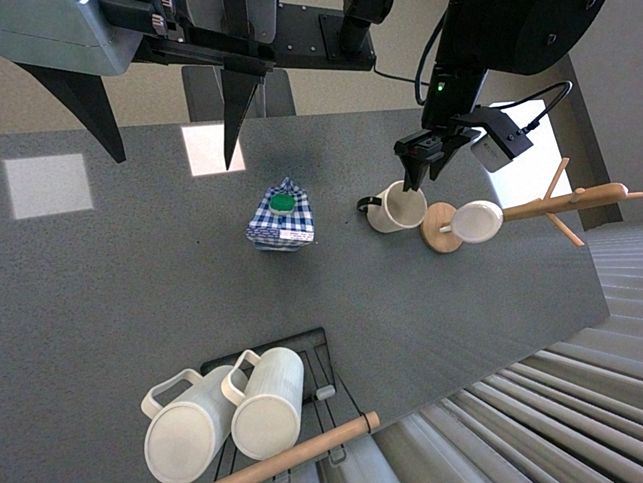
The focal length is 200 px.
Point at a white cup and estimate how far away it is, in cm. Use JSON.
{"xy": [411, 212], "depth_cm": 44.2}
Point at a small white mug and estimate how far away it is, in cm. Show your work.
Position in the image: (475, 221)
Endpoints: (460, 239), (493, 203)
Size in the image = sqrt((493 - 460)**2 + (239 - 203)**2) = 49 px
Physical size ~ 9.3 cm
Distance = focal length * physical size / size in the image = 200 * 9.3 / 49 = 38.0 cm
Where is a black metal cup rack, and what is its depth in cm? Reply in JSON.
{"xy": [299, 451], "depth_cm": 22.0}
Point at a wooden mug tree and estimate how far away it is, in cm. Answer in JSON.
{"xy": [610, 194], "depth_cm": 25.2}
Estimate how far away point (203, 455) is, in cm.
21.8
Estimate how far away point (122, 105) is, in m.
1.120
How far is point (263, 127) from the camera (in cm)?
43.2
